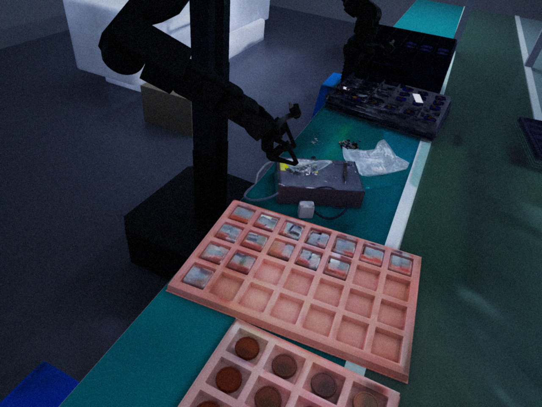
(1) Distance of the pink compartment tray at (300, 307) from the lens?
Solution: The pink compartment tray at (300, 307) has a depth from the camera of 81.7 cm.
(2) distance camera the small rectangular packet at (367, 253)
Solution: In camera coordinates, the small rectangular packet at (367, 253) has a depth of 93.8 cm.
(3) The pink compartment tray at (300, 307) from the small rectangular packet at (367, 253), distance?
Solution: The 3D distance between the pink compartment tray at (300, 307) and the small rectangular packet at (367, 253) comes to 22.7 cm.
